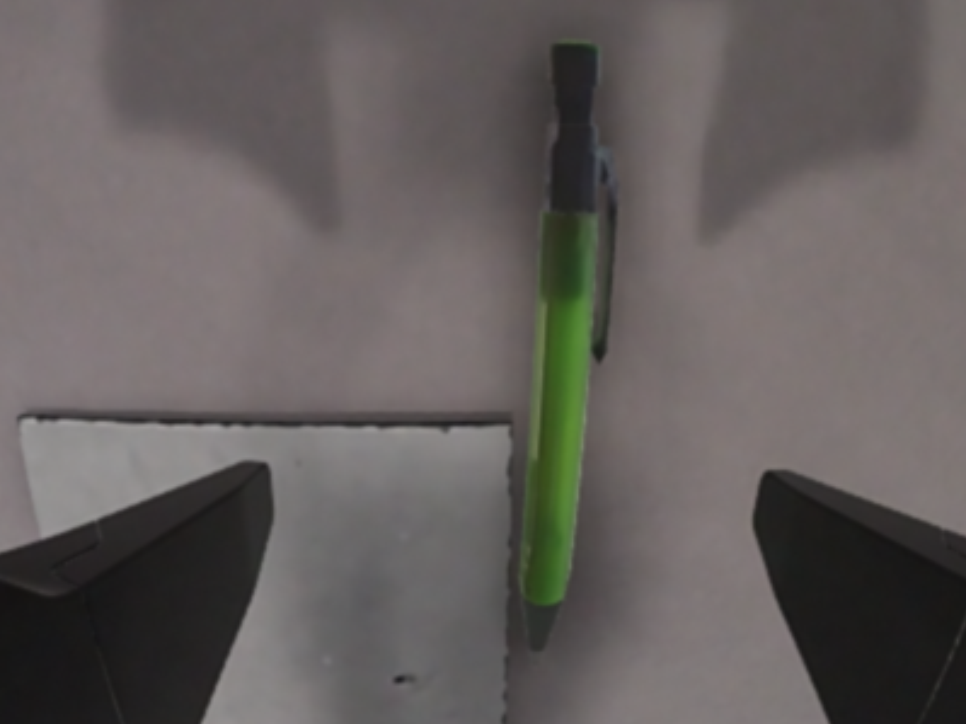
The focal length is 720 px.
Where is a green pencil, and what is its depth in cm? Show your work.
Pixel: (550, 429)
Endpoints: (535, 353), (602, 357)
Span in the image = sqrt((602 - 535)^2 + (357 - 353)^2) = 67 px
Real span: about 1.5 cm
Distance from the camera = focal length * real span / span in the image = 720 * 1.5 / 67 = 16.1 cm
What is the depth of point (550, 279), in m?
0.147
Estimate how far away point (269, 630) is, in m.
0.179
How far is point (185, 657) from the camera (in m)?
0.076
